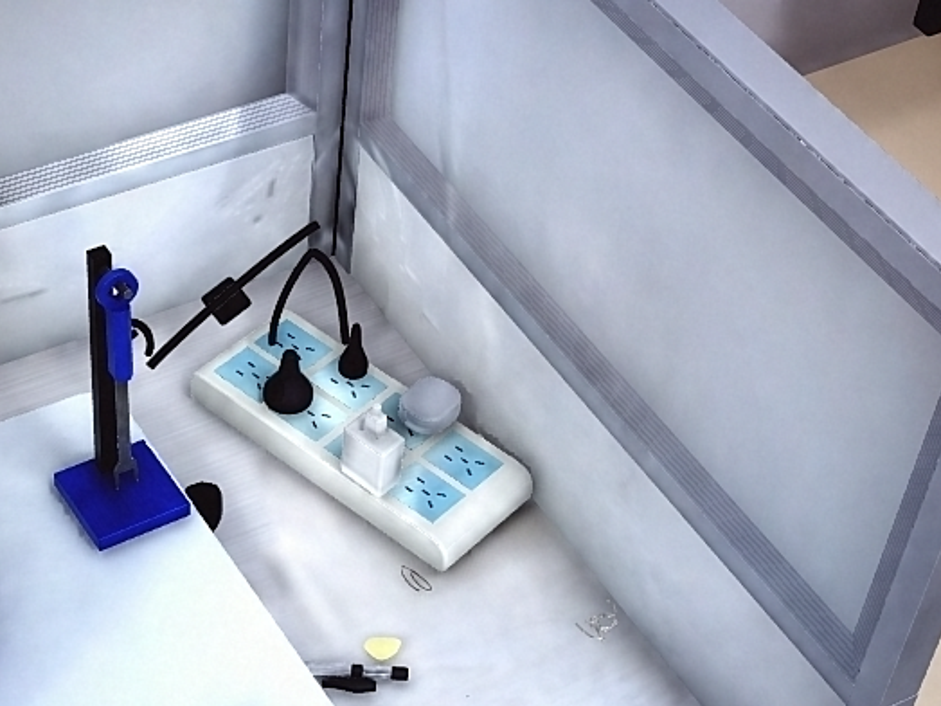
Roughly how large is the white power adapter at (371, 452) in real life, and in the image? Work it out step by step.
True size ≈ 5.3 cm
Endpoints: (350, 423), (394, 484)
Apparent size = √((394 − 350)² + (484 − 423)²) = 75 px
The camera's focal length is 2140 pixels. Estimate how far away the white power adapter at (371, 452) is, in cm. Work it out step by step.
Distance from the camera = focal length × true size ÷ apparent size = 2140 × 5.3 ÷ 75 = 151.2 cm
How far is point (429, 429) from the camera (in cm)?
148.7
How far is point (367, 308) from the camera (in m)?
1.623
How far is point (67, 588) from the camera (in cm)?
134.1
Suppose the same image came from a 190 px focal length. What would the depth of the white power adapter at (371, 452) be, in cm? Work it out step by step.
Distance from the camera = focal length × true size ÷ apparent size = 190 × 5.3 ÷ 75 = 13.4 cm
